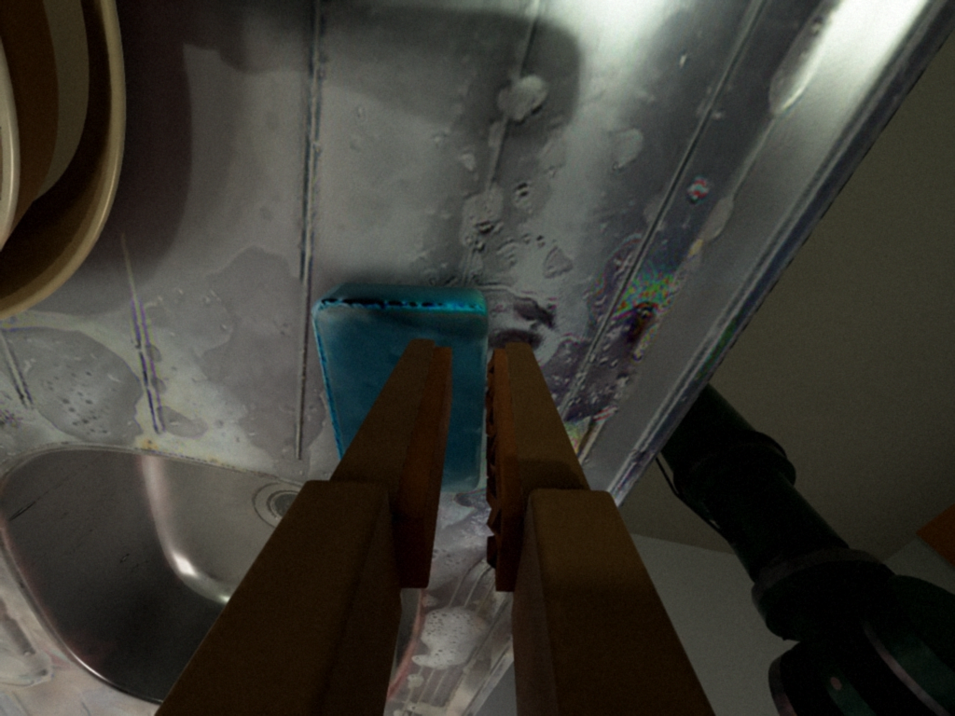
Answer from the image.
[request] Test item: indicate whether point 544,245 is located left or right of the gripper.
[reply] right
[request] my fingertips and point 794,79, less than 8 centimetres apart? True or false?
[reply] false
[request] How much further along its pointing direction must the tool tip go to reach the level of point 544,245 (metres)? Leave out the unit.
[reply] 0.105
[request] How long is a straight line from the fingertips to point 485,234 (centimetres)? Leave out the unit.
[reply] 10.5
